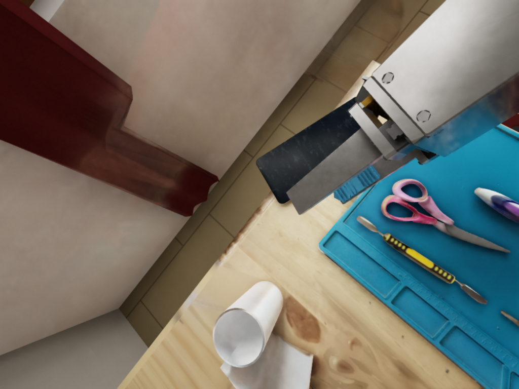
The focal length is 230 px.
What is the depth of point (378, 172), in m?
0.225
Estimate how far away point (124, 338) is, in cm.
116.7
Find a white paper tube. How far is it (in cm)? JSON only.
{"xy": [248, 326], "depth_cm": 25.9}
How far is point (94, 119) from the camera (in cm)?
52.4
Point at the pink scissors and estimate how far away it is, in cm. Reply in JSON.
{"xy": [430, 204], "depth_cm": 26.1}
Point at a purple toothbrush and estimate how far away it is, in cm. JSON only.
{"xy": [495, 198], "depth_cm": 24.3}
